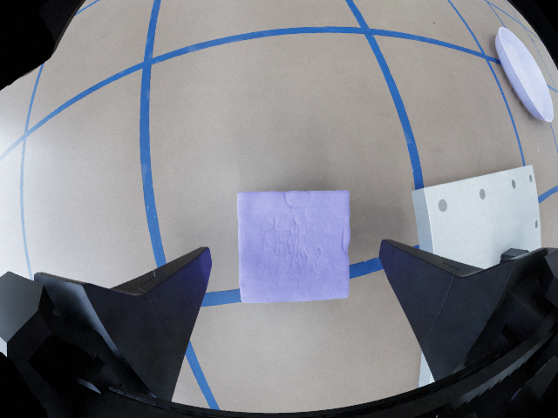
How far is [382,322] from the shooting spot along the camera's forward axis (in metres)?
0.177

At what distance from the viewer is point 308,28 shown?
18.3cm

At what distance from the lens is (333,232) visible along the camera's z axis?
117 mm

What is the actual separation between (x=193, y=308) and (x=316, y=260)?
0.065 m

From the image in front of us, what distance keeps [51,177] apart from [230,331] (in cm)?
26.8

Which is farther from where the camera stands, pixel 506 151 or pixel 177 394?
pixel 506 151

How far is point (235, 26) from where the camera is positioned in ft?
0.593

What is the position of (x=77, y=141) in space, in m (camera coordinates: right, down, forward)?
(-0.221, -0.074, 0.171)

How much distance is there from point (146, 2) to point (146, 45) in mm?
107

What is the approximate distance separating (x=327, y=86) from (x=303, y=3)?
0.127 metres

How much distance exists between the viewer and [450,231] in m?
0.160

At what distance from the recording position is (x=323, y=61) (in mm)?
182

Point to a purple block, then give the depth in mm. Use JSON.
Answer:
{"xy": [279, 256], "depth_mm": 115}

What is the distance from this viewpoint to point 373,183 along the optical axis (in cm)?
18.0

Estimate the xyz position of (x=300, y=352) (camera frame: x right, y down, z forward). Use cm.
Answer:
(1.9, 12.7, 17.3)

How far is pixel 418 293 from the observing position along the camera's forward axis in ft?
0.244
